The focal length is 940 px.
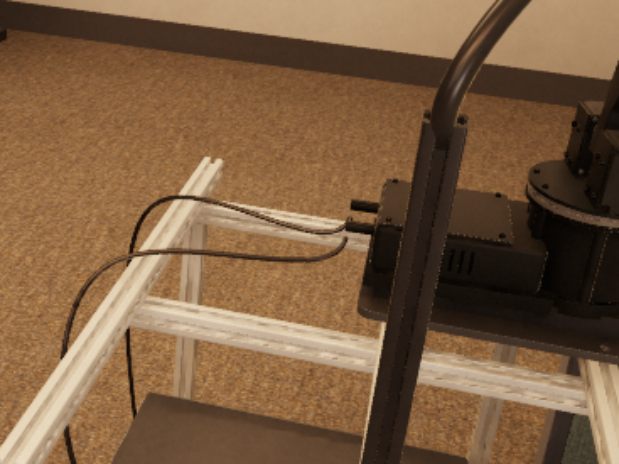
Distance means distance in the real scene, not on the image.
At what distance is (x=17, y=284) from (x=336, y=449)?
3.743ft

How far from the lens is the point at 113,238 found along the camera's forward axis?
1.896m

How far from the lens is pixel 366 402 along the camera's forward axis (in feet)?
4.925

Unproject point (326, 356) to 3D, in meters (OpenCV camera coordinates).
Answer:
(0.012, 0.092, 0.704)

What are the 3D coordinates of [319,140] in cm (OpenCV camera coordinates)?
(2.5, -24.5, 255.2)

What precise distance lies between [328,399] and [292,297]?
1.029 feet

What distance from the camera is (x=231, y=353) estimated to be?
1.575 meters

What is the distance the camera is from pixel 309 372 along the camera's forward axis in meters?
1.556

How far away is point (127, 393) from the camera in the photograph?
1.436m

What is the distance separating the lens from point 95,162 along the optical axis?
224.1 centimetres

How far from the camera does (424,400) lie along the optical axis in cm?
152.6

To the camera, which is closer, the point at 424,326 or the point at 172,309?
the point at 424,326

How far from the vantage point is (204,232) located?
0.913m

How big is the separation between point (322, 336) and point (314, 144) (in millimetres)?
1838

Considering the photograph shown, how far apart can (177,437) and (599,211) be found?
0.331 meters

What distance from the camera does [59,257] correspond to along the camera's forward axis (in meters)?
1.798

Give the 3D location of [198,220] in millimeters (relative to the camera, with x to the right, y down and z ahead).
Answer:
(-106, -11, 894)

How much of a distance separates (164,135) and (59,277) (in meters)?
0.809

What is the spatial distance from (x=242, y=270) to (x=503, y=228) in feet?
3.871
